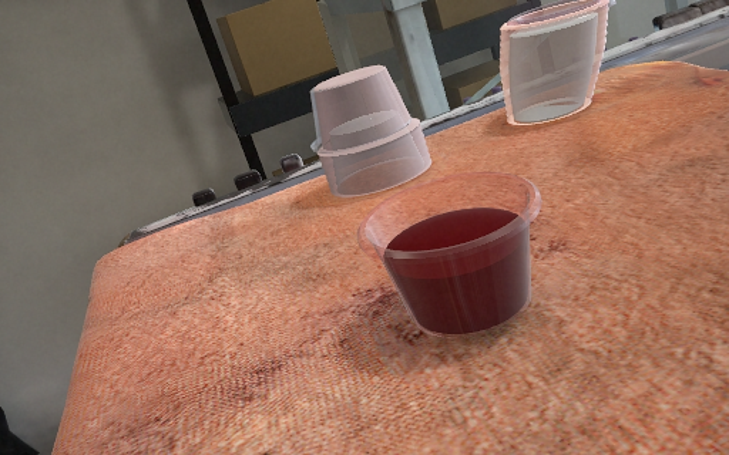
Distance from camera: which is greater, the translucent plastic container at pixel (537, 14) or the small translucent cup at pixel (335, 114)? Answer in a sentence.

Seen from the camera, of the translucent plastic container at pixel (537, 14) and the small translucent cup at pixel (335, 114) the further one is the translucent plastic container.

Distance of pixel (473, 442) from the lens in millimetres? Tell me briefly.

Pixel (473, 442) sits 131 millimetres from the camera.

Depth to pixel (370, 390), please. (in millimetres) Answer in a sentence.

Relative to the camera, pixel (370, 390) sits at a depth of 158 millimetres.

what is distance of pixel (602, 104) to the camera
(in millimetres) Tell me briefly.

In camera coordinates, pixel (602, 104) has a depth of 310 millimetres.

